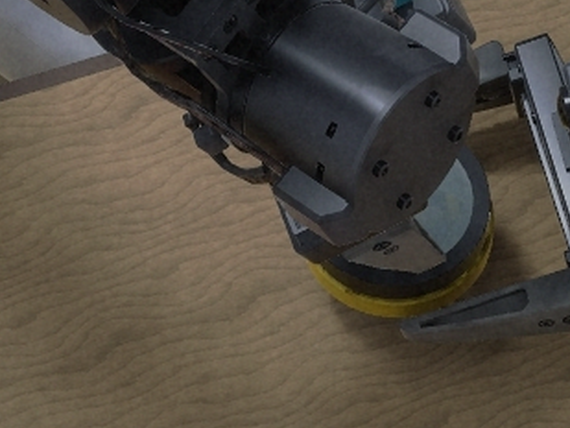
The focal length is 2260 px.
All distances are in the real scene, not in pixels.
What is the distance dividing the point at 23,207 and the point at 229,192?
0.295 ft

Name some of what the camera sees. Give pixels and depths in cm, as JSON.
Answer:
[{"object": "round container", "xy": [432, 301], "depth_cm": 91.4}]

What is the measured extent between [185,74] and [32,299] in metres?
0.268

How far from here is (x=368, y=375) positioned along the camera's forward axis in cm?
94.0

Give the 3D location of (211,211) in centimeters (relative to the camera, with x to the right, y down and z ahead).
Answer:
(-3.2, -0.1, 97.9)

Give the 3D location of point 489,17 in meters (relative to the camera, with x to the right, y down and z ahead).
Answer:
(0.092, -0.089, 1.017)

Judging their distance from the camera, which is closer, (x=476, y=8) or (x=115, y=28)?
(x=115, y=28)

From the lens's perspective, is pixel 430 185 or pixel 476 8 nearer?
pixel 430 185

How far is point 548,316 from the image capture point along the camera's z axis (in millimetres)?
897

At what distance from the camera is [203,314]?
3.138 feet

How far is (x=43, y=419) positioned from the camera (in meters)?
0.938

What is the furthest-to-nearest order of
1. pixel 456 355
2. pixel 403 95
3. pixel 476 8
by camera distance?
pixel 476 8 > pixel 456 355 > pixel 403 95

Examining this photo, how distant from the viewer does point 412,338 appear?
913 mm

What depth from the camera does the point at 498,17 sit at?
1017 mm

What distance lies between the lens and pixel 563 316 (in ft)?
2.946

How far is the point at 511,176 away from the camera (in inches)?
38.55

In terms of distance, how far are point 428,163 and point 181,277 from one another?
0.271 meters

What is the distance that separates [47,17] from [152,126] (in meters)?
0.118
